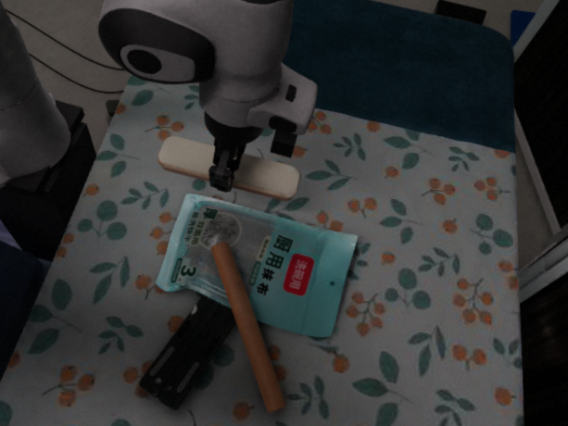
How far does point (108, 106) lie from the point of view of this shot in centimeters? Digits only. 173.6
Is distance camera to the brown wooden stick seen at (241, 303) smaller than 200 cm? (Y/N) Y
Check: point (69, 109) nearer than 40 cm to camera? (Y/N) N
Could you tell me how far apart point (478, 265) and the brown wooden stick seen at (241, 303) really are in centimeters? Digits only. 38.9
